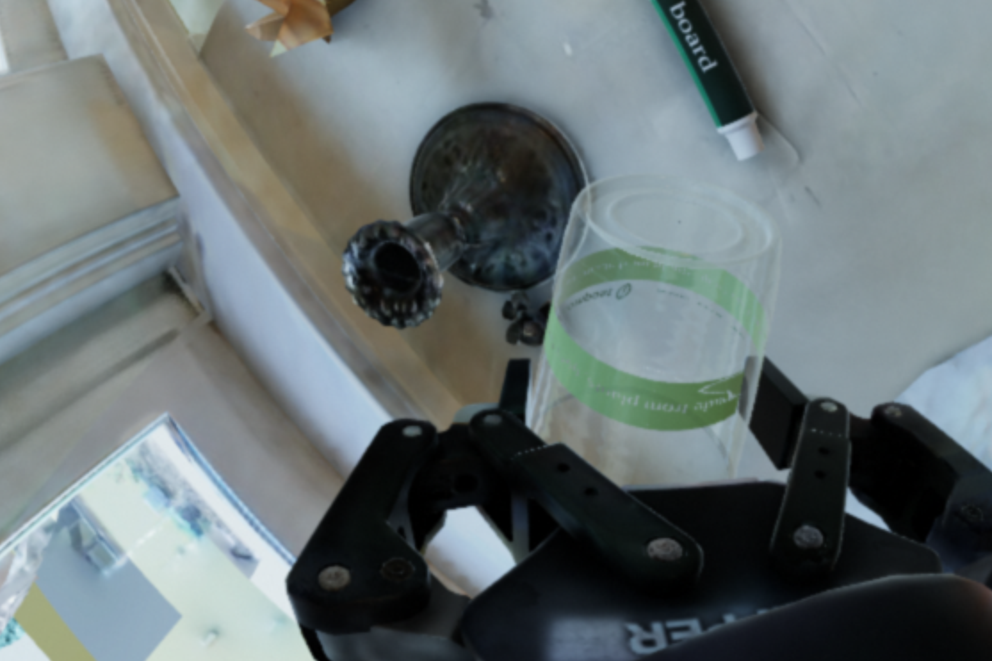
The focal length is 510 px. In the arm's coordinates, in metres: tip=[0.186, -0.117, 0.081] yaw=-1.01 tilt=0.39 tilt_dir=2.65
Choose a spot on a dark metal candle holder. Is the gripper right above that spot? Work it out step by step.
Dark metal candle holder: pixel (479, 161)
Going straight down, the gripper lands at: (649, 337)
Offset right in the picture ≈ -0.085 m
Offset up in the picture ≈ 0.056 m
Picture right, in the arm's axes = (cos(yaw), sin(yaw)) = (cos(-1.01), sin(-1.01)) = (0.532, -0.847)
Picture up, in the arm's axes = (-sin(yaw), cos(yaw)) = (0.847, 0.532)
Move = offset right · picture right + offset up · picture up = -0.085 · (0.532, -0.847) + 0.056 · (0.847, 0.532) = (0.002, 0.102) m
Target = tip + move = (0.186, -0.117) + (0.002, 0.102) = (0.188, -0.015) m
Length of the move = √(0.002² + 0.102²) = 0.102 m
Lined up (within 0.02 m)? 0.102 ≥ 0.02, so no
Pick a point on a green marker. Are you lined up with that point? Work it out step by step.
Green marker: pixel (691, 41)
Going straight down, the gripper lands at: (649, 337)
Offset right in the picture ≈ 0.004 m
Offset up in the picture ≈ 0.111 m
Picture right, in the arm's axes = (cos(yaw), sin(yaw)) = (cos(-1.01), sin(-1.01)) = (0.532, -0.847)
Picture up, in the arm's axes = (-sin(yaw), cos(yaw)) = (0.847, 0.532)
Move = offset right · picture right + offset up · picture up = 0.004 · (0.532, -0.847) + 0.111 · (0.847, 0.532) = (0.096, 0.056) m
Target = tip + move = (0.186, -0.117) + (0.096, 0.056) = (0.282, -0.061) m
Length of the move = √(0.096² + 0.056²) = 0.111 m
Lined up (within 0.02 m)? 0.111 ≥ 0.02, so no
